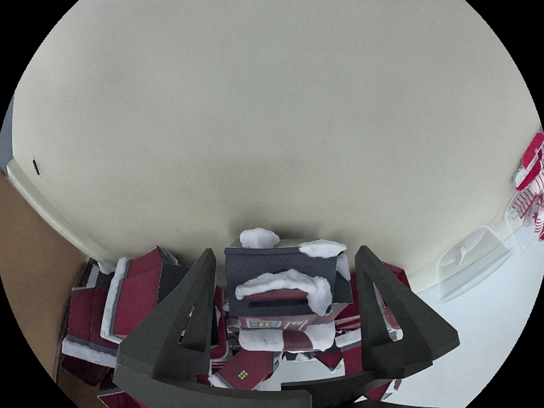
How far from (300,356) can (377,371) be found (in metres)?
0.24

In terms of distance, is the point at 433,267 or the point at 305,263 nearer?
the point at 305,263

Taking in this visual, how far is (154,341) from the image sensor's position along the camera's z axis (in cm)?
4.8

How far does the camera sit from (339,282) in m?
0.12

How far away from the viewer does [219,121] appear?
0.08m

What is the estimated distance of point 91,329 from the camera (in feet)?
0.31

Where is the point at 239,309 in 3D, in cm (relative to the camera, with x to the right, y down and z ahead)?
(-1.8, 6.0, 9.8)

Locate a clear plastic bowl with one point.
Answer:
[466,265]

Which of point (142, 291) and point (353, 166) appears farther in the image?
point (142, 291)

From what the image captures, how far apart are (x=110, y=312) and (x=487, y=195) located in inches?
14.83

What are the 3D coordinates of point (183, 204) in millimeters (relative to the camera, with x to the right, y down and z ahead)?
(-57, 0, 115)

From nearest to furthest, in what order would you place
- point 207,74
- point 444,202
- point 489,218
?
1. point 207,74
2. point 444,202
3. point 489,218

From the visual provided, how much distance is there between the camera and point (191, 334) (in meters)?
0.09

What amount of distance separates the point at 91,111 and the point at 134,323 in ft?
0.47

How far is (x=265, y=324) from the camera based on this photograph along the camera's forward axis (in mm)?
127

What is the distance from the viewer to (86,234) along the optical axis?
14.5 centimetres

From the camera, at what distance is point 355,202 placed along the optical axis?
115 mm

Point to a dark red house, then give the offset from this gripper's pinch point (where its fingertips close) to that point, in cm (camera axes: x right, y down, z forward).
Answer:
[294,305], offset (0.4, 2.9, -1.1)
